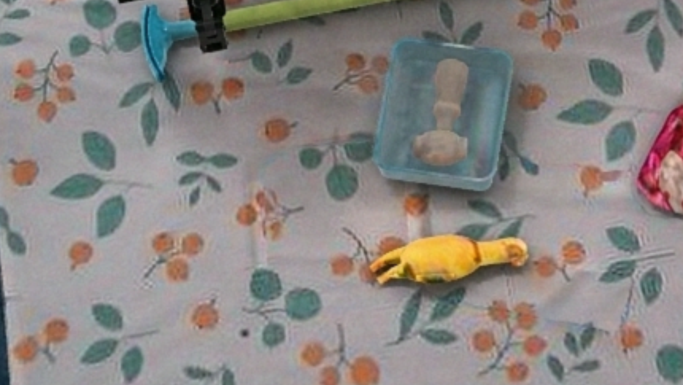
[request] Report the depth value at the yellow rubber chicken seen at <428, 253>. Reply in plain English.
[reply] Looks like 360 cm.
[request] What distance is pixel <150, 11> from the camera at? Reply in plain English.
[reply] Around 373 cm.
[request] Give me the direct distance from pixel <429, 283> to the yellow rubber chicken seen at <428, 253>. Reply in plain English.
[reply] I'd say 3 cm.
